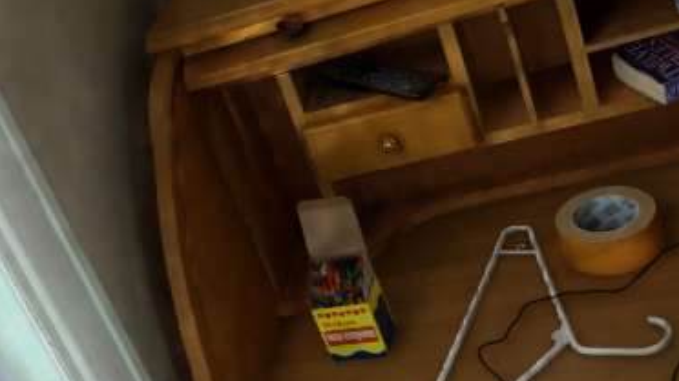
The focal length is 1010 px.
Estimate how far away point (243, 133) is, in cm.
139.6
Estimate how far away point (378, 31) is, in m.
1.164
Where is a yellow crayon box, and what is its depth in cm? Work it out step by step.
Pixel: (329, 232)
Endpoints: (311, 200), (368, 359)
Size in pixels = √((368 - 311)² + (359 - 200)²) = 169 px
Physical size ≈ 20.4 cm
Distance from the camera = focal length · physical size / size in pixels = 1010 · 20.4 / 169 = 121.9 cm
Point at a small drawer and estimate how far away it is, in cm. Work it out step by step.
Pixel: (395, 146)
Endpoints: (312, 154), (472, 114)
Size in pixels = √((472 - 312)² + (154 - 114)²) = 165 px
Physical size ≈ 20.8 cm
Distance from the camera = focal length · physical size / size in pixels = 1010 · 20.8 / 165 = 127.3 cm
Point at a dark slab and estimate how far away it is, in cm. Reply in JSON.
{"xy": [336, 75], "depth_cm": 132.4}
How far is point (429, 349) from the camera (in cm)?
120.4
